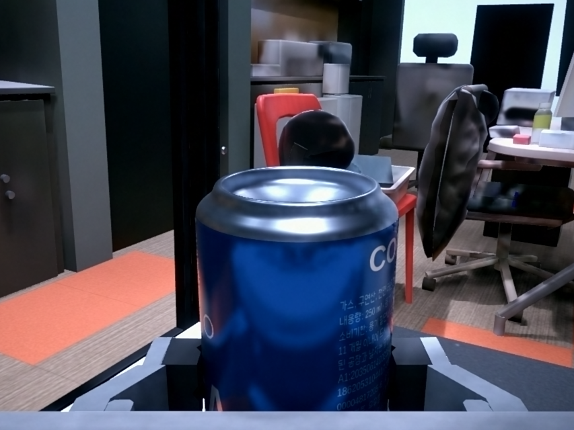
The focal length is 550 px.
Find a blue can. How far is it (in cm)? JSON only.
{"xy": [321, 283], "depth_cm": 12.2}
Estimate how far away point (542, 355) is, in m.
1.88
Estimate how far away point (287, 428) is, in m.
0.11
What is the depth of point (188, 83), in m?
0.47
